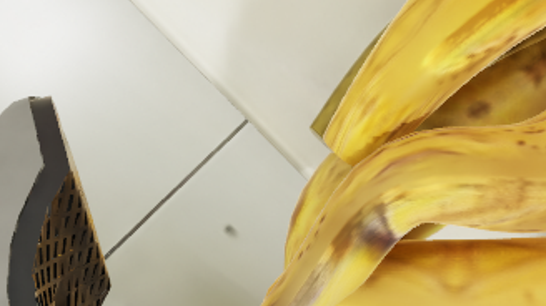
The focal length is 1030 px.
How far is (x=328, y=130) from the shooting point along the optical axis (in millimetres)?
219

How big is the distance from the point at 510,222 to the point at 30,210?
0.421 feet

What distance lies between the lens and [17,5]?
116.0 cm

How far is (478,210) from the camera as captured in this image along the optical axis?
0.686 ft

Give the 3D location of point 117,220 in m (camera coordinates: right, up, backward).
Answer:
(-0.182, -0.081, -1.256)

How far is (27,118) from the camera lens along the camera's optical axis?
0.389 ft

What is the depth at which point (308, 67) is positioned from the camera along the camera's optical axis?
283 millimetres

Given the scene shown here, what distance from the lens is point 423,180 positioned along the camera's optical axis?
0.671ft

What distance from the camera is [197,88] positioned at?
123.5 cm

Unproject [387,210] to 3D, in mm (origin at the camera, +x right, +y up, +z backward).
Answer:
(23, -11, -207)

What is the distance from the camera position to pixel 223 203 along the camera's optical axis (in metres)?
1.284

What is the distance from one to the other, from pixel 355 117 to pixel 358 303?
0.041 meters

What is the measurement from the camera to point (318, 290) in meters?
0.220

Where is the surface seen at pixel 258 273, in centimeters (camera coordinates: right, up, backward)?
(-1.8, -15.4, -132.4)
